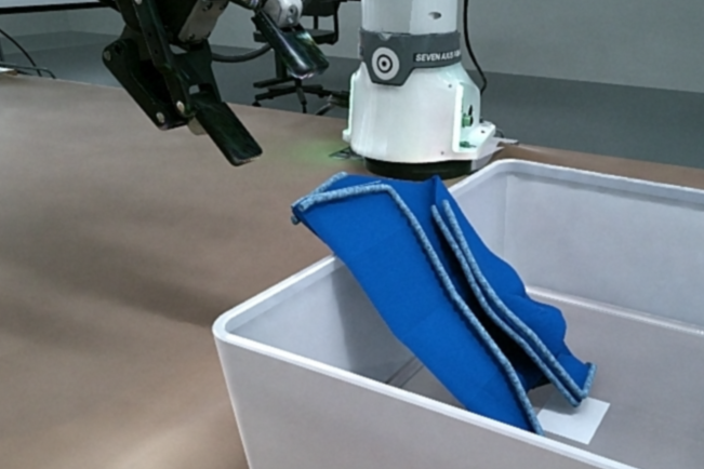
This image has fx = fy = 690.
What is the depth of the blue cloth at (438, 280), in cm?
40.6
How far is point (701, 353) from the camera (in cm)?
48.0
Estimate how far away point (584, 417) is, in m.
0.410
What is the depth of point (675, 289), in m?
0.509
